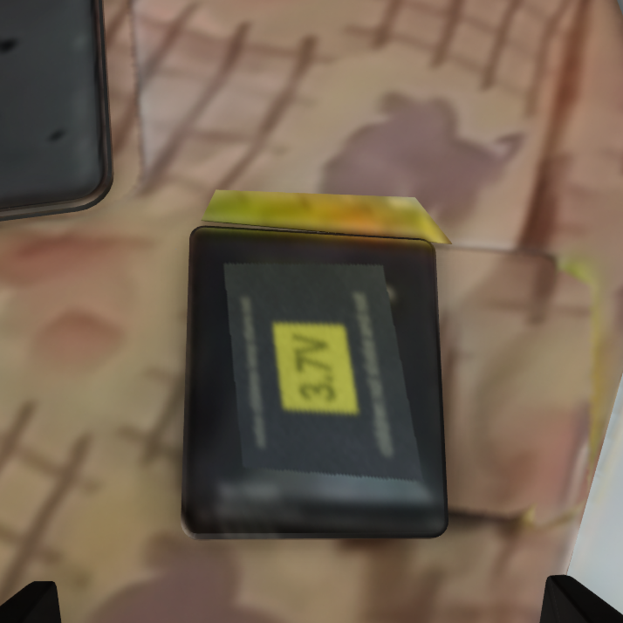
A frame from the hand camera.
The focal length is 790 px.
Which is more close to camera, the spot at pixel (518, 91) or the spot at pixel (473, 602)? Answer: the spot at pixel (473, 602)
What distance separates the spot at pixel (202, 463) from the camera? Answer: 0.145 m
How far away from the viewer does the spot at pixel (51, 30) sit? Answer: 0.184 m
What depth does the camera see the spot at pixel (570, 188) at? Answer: 0.173 m
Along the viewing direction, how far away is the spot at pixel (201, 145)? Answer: 0.175 m
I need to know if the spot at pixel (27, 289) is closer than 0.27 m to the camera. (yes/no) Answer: yes
